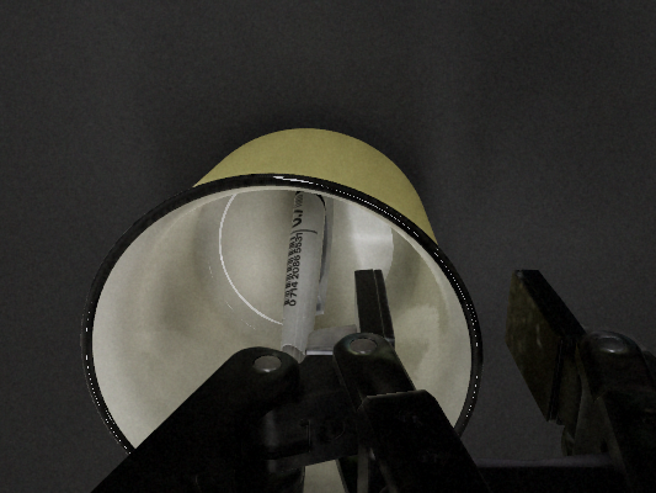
Along the camera's viewing axis, the surface at 17,419 is 27 cm out.
From the viewpoint of this photo, the surface at 479,218 is 23 cm away.
Relative to the camera, the surface at 384,213 sits at a depth of 14 cm.
The Euclidean distance from the surface at 252,194 to the surface at 17,419 measures 15 cm.
Out of the surface at 447,376 and the surface at 234,118, closest to the camera is the surface at 447,376.
The distance from the camera to the surface at 111,184 is 23 cm.
